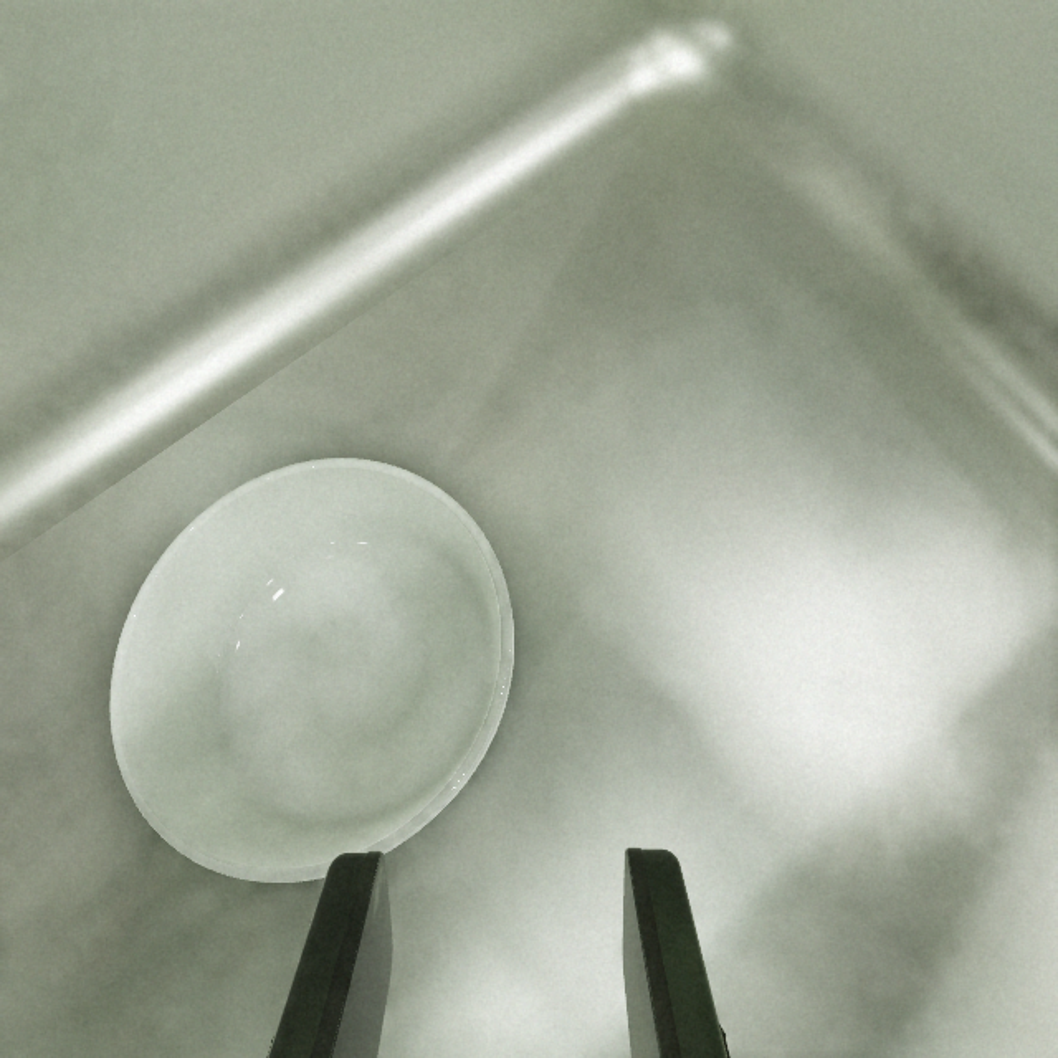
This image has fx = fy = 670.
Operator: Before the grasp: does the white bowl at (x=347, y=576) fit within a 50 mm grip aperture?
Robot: no
